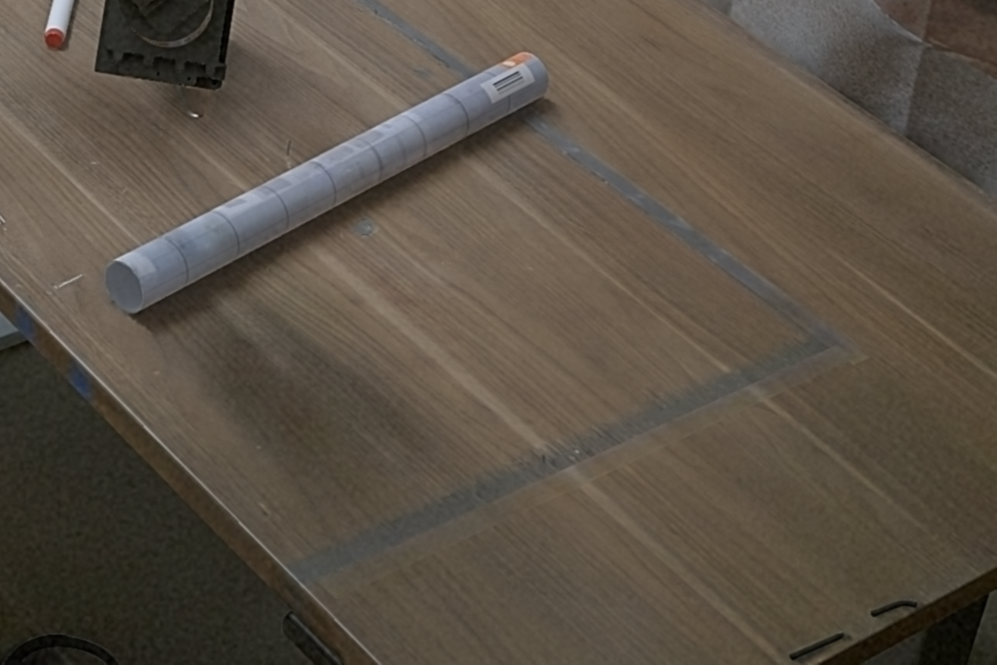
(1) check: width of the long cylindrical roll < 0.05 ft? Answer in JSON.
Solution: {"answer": false}
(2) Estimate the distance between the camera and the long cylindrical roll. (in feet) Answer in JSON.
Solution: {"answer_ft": 6.7}
